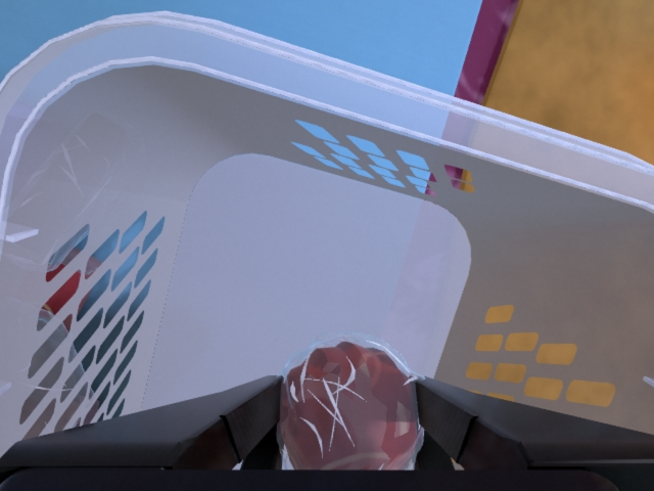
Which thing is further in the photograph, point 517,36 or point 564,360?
point 564,360

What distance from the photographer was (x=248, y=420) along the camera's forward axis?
0.086 m

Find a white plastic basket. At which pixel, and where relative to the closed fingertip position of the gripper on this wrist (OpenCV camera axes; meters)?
[268,242], offset (-0.035, -0.044, 0.108)

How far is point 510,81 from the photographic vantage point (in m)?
0.460

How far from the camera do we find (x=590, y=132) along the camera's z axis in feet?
1.560

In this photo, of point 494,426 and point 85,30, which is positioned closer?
point 494,426

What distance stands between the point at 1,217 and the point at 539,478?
4.51 inches

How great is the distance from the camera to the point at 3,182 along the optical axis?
10.6 centimetres

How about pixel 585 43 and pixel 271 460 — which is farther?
pixel 585 43

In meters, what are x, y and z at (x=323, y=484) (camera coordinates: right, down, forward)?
(0.000, 0.025, 0.050)

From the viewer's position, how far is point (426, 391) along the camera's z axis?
0.103 metres

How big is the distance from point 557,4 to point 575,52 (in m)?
0.049

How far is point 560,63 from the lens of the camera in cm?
46.0

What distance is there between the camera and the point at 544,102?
466 millimetres

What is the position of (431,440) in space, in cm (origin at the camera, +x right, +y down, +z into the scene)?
(2.6, 4.8, 11.6)

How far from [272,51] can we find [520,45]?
0.430 m

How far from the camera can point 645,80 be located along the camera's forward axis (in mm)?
469
